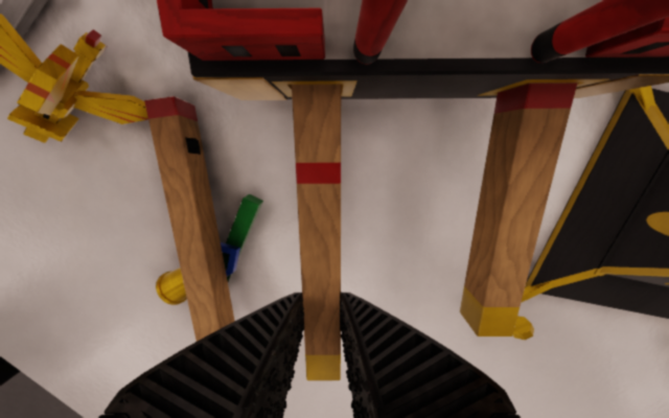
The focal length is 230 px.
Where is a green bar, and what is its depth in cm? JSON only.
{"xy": [233, 238], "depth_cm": 14.4}
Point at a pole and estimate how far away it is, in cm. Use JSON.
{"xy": [321, 181], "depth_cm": 6.7}
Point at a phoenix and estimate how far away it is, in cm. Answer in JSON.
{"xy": [67, 91], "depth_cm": 11.0}
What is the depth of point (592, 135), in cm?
13.4
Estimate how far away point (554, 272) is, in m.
0.150
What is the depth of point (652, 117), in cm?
12.2
